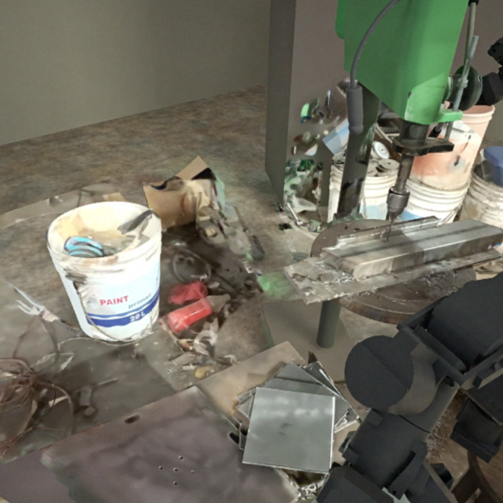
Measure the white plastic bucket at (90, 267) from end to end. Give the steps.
Physical size ≈ 47.9 cm
Edge pixels: (103, 202), (103, 341)
Size in pixels = 341 − 202 = 139 px
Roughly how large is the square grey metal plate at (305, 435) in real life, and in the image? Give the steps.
Physical size ≈ 12.5 cm
Edge pixels: (249, 424), (334, 435)
Size in pixels = √((334 − 249)² + (435 − 424)²) = 86 px
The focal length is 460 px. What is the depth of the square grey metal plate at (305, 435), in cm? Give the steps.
Distance from the camera = focal length × physical size ÷ size in pixels = 460 × 12.5 ÷ 86 = 66.9 cm
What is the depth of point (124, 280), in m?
1.423
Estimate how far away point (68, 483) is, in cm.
54.1
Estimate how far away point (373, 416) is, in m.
0.418
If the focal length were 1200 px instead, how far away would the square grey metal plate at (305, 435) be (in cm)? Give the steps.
Distance from the camera = focal length × physical size ÷ size in pixels = 1200 × 12.5 ÷ 86 = 174.4 cm
